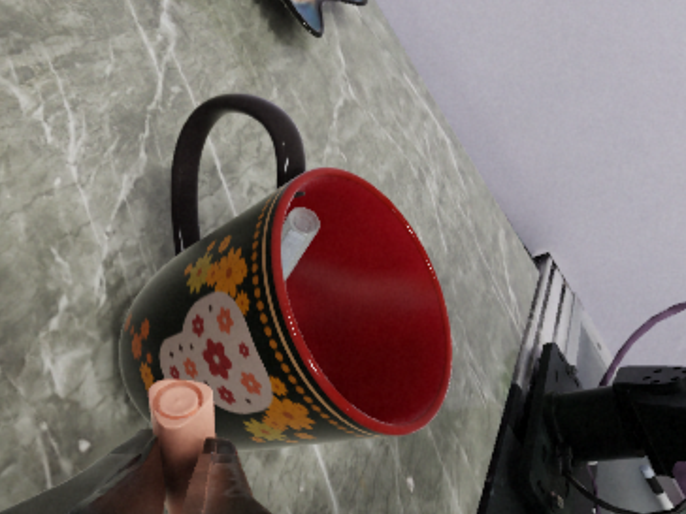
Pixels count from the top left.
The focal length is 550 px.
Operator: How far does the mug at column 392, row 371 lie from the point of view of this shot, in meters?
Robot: Depth: 0.256 meters.
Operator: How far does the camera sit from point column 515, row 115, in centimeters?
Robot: I'd estimate 75.6 centimeters.
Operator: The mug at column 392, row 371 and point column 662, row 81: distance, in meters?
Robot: Looks like 0.596 meters.
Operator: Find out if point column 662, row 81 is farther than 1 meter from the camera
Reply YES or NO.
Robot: NO.
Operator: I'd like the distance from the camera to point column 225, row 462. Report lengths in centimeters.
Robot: About 9.1 centimeters.
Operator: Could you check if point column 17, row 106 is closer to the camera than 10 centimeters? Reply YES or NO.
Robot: NO.
